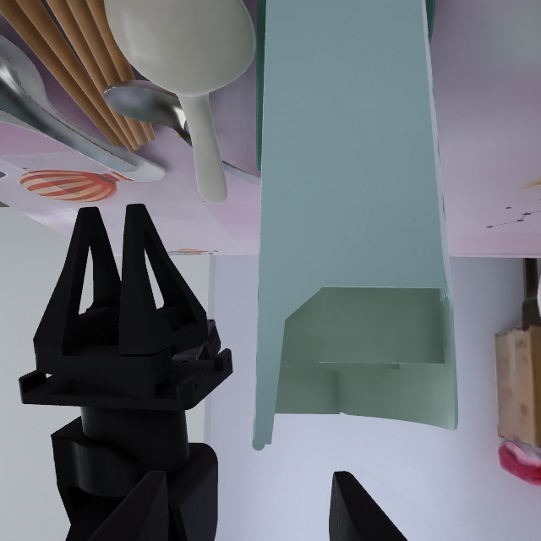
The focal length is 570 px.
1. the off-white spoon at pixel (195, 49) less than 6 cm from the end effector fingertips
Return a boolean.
false
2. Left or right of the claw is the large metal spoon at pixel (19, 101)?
left
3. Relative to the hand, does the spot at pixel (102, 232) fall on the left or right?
left
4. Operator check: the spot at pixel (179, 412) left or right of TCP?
left
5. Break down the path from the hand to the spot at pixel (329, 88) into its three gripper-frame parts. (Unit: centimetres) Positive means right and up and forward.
[2.0, 6.4, 7.2]
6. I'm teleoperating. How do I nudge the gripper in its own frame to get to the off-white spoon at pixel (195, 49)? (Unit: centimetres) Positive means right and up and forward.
[-1.8, 7.2, 11.9]
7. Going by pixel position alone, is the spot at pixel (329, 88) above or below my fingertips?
above
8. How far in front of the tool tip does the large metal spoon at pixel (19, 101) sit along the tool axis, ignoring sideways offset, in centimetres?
18.4
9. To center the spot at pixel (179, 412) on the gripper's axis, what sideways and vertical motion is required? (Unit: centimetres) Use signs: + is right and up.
[-4.2, -11.9]
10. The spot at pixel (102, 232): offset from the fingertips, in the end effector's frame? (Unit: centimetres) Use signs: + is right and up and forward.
[-8.6, -3.0, 22.7]
